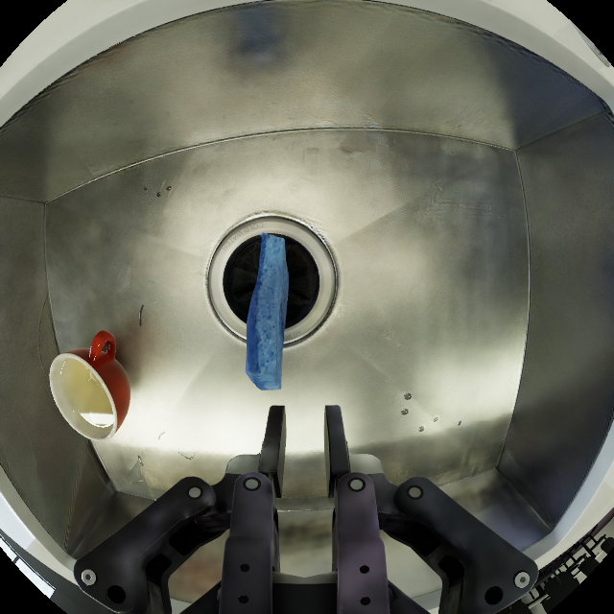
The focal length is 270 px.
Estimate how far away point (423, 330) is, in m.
0.241
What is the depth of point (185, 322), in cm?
23.8
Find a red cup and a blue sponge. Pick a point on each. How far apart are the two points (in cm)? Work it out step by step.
Red cup: pixel (78, 374), depth ≈ 18.6 cm
Blue sponge: pixel (261, 315), depth ≈ 16.7 cm
Offset across the image ≈ 20.1 cm
Depth offset = 18.6 − 16.7 = 1.9 cm
Total distance = √(offset across the image² + depth offset²) = √(20.1² + 1.9²) = 20.2 cm
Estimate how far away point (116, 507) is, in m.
0.233
